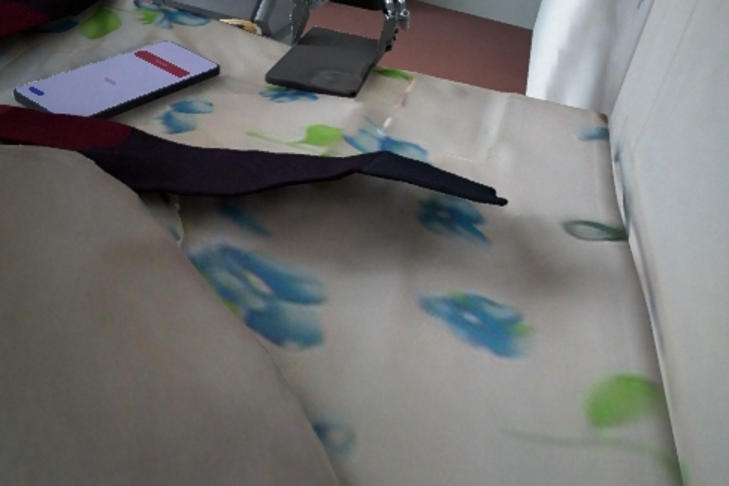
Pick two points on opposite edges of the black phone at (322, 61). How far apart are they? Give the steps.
Physical span: about 9.0 cm
Edge pixels: (283, 53), (371, 71)
Span in pixels = sqrt((371 - 283)^2 + (71 - 53)^2) = 90 px
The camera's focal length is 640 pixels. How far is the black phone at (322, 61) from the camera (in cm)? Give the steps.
Distance = focal length * physical span / span in pixels = 640 * 9.0 / 90 = 64.0 cm
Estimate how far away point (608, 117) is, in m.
0.647
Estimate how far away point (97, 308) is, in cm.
25.4
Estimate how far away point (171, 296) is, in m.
0.274
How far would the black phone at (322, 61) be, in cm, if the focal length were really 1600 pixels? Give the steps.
Distance = focal length * physical span / span in pixels = 1600 * 9.0 / 90 = 160.0 cm
